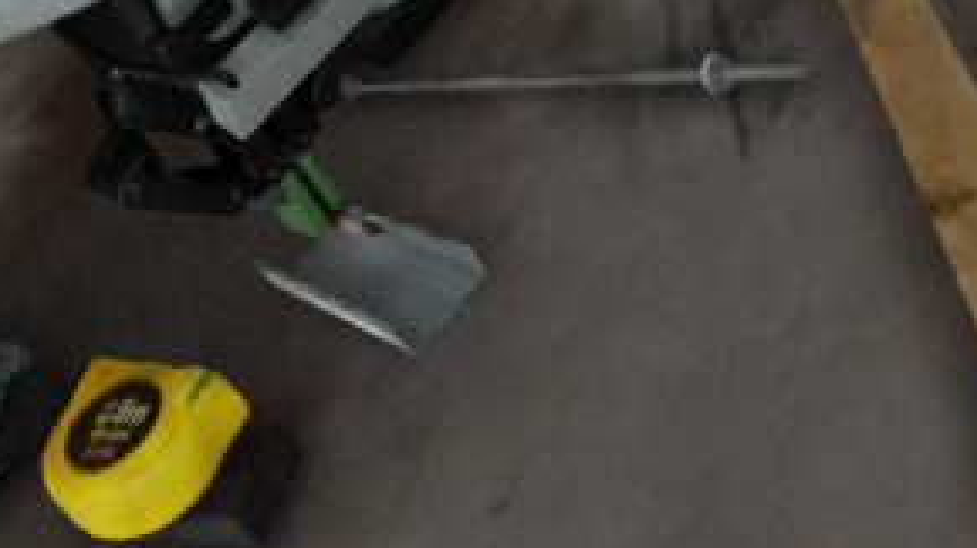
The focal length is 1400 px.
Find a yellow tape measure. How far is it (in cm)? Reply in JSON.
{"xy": [103, 458], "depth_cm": 52.4}
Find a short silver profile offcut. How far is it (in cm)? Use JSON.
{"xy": [397, 265], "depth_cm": 62.3}
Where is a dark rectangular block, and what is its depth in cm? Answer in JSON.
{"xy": [245, 509], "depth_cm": 52.5}
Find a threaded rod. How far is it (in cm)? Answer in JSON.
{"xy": [721, 69], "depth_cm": 57.3}
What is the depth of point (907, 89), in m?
0.484
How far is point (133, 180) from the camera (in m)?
0.506
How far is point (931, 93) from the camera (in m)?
0.476
